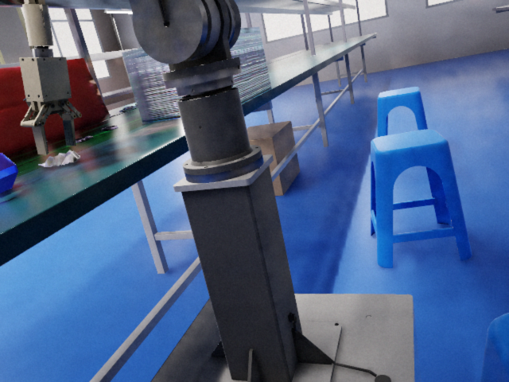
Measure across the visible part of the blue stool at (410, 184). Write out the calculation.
Real size: about 42.7 cm
Opposite edges: (402, 132), (420, 240)
Size in pixels = sqrt((420 - 402)^2 + (240 - 132)^2) = 109 px
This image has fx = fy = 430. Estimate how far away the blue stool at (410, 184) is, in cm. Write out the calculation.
Depth = focal length * real size / size in pixels = 430 * 42.7 / 109 = 168.4 cm
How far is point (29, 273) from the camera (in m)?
2.358
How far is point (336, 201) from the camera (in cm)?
242.4
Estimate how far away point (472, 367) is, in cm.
112.8
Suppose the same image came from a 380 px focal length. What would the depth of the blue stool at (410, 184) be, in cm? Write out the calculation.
Depth = focal length * real size / size in pixels = 380 * 42.7 / 109 = 148.9 cm
